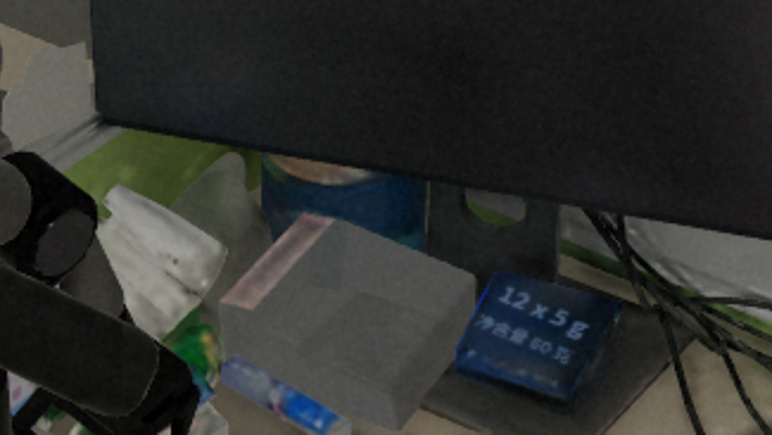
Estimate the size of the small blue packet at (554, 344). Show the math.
Actual span ~ 11.0 cm
Edge pixels: (473, 311), (614, 368)
Apparent span = sqrt((614 - 473)**2 + (368 - 311)**2) = 152 px
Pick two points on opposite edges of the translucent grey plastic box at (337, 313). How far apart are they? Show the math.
Actual span ~ 16.1 cm
Edge pixels: (244, 275), (451, 361)
Apparent span = sqrt((451 - 244)**2 + (361 - 275)**2) = 224 px
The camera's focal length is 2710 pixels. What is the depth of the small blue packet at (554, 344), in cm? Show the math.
Depth = focal length * actual span / apparent span = 2710 * 11.0 / 152 = 196.1 cm
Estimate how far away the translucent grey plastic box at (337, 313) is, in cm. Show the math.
Depth = focal length * actual span / apparent span = 2710 * 16.1 / 224 = 194.8 cm
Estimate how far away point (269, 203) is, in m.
2.047
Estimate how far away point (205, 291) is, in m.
1.935
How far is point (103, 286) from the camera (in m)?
1.702
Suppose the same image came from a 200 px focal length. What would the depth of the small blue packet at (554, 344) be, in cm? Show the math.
Depth = focal length * actual span / apparent span = 200 * 11.0 / 152 = 14.5 cm
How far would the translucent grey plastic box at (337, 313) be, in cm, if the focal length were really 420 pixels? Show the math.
Depth = focal length * actual span / apparent span = 420 * 16.1 / 224 = 30.2 cm
